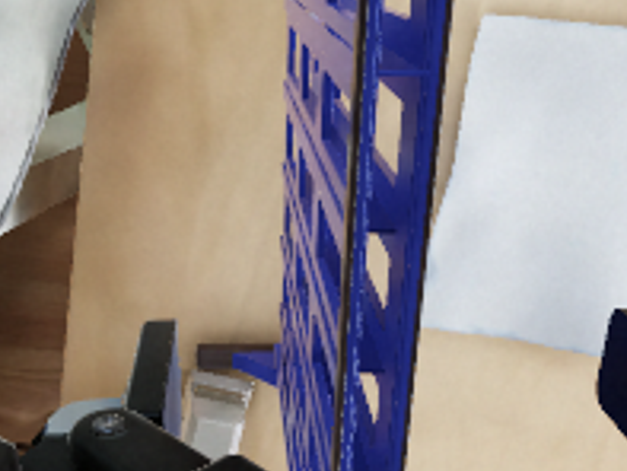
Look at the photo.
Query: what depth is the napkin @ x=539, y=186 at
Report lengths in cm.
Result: 42.5 centimetres
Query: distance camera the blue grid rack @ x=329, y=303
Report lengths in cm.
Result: 20.6 centimetres
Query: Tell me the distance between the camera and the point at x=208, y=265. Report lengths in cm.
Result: 42.5 centimetres
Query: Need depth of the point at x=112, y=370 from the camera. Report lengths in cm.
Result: 44.0 centimetres
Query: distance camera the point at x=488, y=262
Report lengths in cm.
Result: 43.7 centimetres
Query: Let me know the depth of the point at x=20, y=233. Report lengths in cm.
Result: 116.6 centimetres
